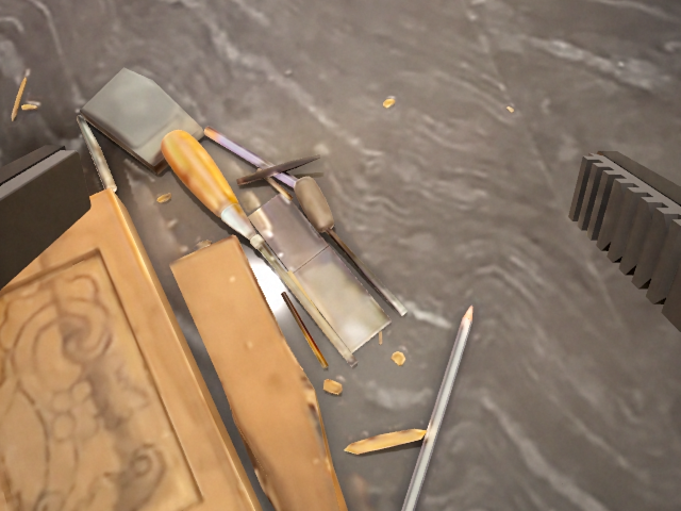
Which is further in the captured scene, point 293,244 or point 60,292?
point 293,244

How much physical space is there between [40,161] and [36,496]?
0.310 m

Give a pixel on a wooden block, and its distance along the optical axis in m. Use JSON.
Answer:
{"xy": [292, 413], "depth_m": 0.346}

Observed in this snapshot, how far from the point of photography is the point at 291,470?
0.332m

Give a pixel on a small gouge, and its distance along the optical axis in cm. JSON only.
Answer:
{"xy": [315, 213], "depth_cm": 41.1}

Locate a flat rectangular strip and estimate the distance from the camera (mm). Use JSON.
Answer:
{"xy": [356, 322], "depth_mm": 392}

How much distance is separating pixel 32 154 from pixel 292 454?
28.9 centimetres

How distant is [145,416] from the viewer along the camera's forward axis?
333 mm

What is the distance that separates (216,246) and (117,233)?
0.241ft

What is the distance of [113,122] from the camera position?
17.82 inches

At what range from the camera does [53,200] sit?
85 millimetres

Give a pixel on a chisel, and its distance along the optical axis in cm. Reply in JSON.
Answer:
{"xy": [202, 184], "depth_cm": 41.1}

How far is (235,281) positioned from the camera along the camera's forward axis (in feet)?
1.260

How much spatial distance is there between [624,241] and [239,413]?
1.013 feet

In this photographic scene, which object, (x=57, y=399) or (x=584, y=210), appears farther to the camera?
(x=57, y=399)

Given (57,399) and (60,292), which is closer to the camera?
(57,399)

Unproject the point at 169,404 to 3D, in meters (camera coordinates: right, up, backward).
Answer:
(-0.112, -0.098, -0.334)

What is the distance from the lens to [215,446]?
0.324 m

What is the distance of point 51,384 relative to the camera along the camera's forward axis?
339 mm

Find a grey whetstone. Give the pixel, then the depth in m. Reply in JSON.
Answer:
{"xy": [127, 111], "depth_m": 0.458}

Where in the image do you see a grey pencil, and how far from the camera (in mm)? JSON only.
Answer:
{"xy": [428, 449], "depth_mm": 351}

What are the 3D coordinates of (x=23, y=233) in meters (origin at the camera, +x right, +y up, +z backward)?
(-0.048, 0.003, -0.077)

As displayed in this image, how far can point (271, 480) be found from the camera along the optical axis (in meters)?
0.329
